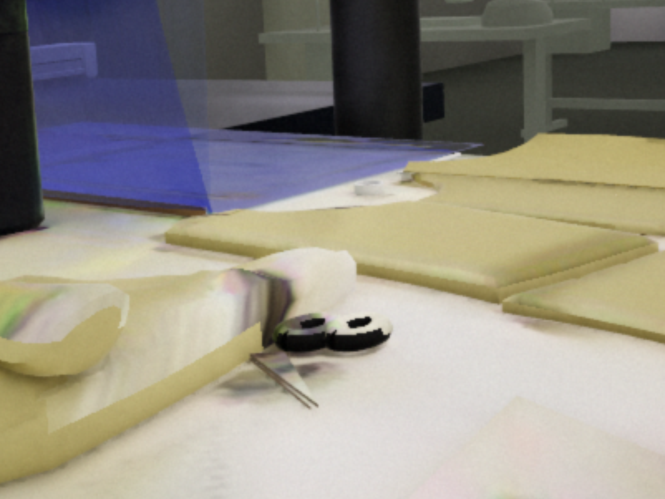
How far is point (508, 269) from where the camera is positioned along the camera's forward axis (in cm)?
87.9

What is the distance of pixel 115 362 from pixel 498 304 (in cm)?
30.7

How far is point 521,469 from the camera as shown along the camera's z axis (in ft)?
1.851

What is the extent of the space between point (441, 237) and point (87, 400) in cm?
43.9

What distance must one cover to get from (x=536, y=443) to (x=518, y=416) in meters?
0.035

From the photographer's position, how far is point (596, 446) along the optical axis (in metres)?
0.589

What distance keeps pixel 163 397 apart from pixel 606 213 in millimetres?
546

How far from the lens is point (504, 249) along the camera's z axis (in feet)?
3.088

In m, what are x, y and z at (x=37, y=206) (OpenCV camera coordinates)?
(-0.283, -0.041, 1.159)

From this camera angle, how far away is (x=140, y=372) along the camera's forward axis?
65.4 cm

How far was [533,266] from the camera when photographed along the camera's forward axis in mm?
889

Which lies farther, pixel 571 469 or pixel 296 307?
pixel 296 307

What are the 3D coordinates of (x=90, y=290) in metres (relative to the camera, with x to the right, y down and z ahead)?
(-0.125, 0.022, 0.627)

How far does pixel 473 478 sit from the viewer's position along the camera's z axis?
55.7 cm

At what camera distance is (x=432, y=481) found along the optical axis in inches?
21.81
